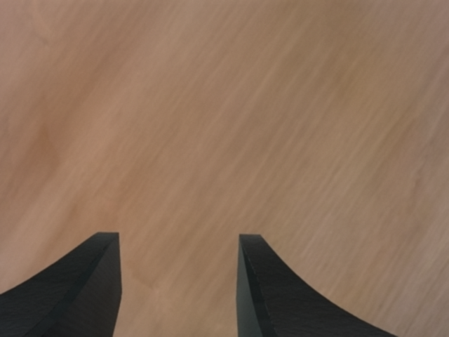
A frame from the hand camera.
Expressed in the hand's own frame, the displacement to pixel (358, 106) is 3.8in to the right, 0.6in up and 5.7in forward.
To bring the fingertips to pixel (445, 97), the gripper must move 5.9in to the right, 0.8in up and 5.9in forward.
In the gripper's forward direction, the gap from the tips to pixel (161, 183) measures 4.9in.
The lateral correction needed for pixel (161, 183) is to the left.
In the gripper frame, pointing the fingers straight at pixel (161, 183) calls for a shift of 0.8in to the left and 1.0in down.
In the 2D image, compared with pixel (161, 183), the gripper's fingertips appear lower.
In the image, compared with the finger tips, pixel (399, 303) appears lower.
